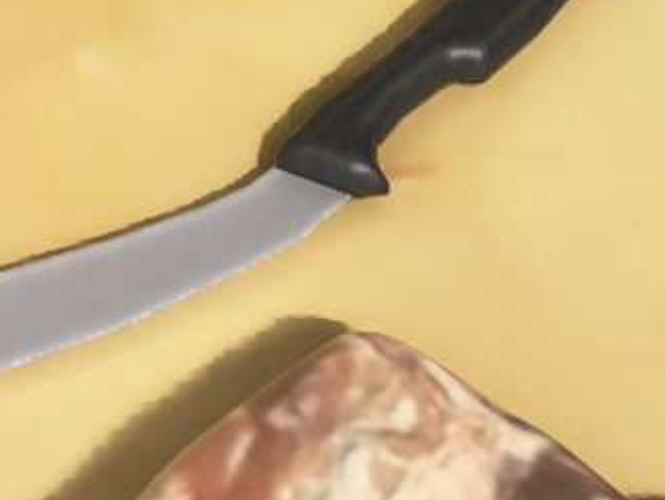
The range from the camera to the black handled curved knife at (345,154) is ninety-one centimetres.
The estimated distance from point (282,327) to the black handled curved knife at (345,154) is five centimetres.
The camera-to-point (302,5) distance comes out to ninety-six centimetres.
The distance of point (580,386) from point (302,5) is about fifteen centimetres.
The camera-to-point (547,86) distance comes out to ninety-five centimetres.
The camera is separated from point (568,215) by ninety-three centimetres.
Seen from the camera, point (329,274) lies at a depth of ninety-one centimetres.
